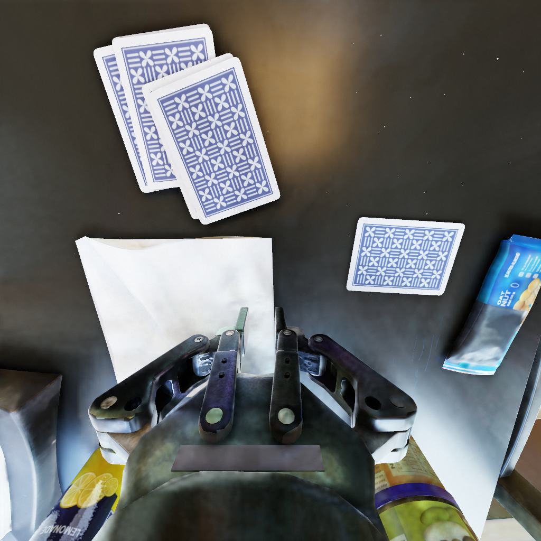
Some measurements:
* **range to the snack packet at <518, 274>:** 6.6 inches
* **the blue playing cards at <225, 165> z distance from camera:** 5.7 inches
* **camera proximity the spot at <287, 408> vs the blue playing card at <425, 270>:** the spot at <287, 408>
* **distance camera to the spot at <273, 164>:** 6.1 inches
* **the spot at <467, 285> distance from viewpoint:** 7.2 inches
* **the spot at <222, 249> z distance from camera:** 6.7 inches
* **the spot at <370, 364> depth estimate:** 8.1 inches
